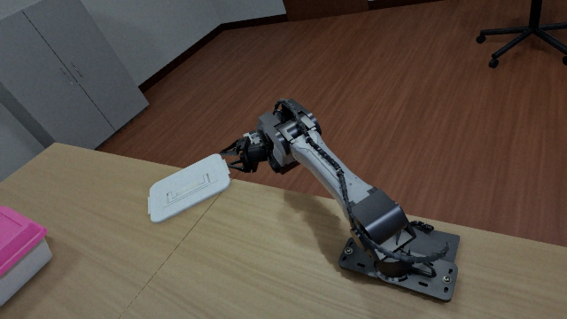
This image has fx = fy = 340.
(1) Out of the white box lid at column 183, row 194 and pixel column 501, row 201, which is closer in?
Solution: The white box lid at column 183, row 194.
(2) For this image, determine the depth of pixel column 351, row 77. Use feet.
Solution: 8.7 ft.
(3) what is distance of pixel column 564, row 151 to the camera
Use feet.
Solution: 5.0 ft.
(4) Next: pixel column 42, row 170 or pixel column 173, row 242, which is closer to the camera?
Solution: Pixel column 173, row 242.
(5) Which is the closer of the two, pixel column 368, row 312 or pixel column 528, row 89?
Solution: Pixel column 368, row 312.
(6) need distance the white box lid at column 183, row 194 to pixel column 368, row 312
Use feet.
Solution: 2.0 ft.
(7) Between pixel column 528, row 89 and pixel column 351, row 77, what's the distance in feet?
Solution: 3.8 ft.
